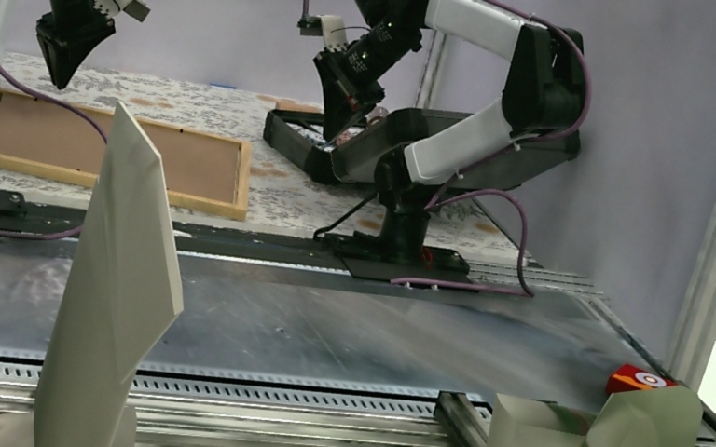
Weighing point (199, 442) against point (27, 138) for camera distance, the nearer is point (199, 442).
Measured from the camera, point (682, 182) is 2.2 metres away.
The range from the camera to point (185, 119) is 2.7 metres.
